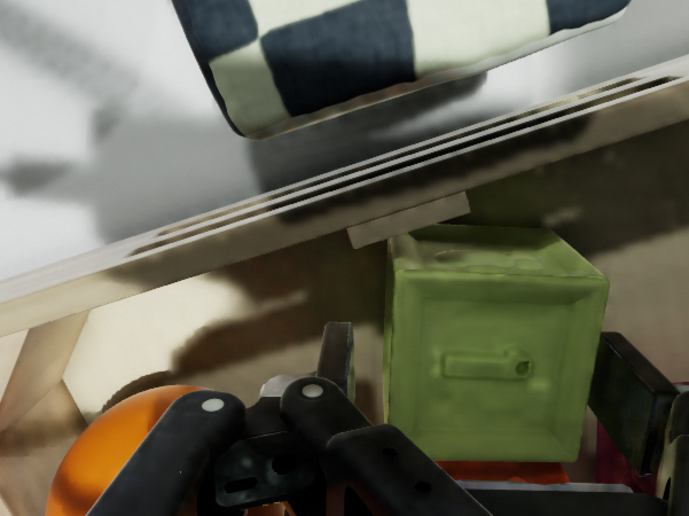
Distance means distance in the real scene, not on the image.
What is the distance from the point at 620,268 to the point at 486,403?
75 mm

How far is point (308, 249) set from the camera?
7.70 inches

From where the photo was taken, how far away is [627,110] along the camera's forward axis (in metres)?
0.13

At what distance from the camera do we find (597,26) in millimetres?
106

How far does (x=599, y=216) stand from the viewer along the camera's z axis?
18.9cm

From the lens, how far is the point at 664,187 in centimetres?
18.6

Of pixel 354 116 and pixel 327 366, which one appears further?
pixel 354 116

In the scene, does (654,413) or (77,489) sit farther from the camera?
(77,489)

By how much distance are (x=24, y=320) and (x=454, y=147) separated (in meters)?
0.12

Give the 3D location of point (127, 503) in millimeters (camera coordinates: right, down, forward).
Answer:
(-31, 35, 85)

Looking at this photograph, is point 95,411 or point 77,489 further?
point 95,411

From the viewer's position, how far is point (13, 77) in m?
0.19

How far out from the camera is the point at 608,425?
0.480 ft

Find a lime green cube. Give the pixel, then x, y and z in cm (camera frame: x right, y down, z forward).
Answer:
(518, 306), at (4.4, 1.2, 14.7)

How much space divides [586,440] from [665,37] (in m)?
0.14

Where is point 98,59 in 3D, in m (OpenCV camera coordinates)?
(-0.075, -0.061, 0.186)

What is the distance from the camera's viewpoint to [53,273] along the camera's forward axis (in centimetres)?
17.5

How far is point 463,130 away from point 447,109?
0.01 metres
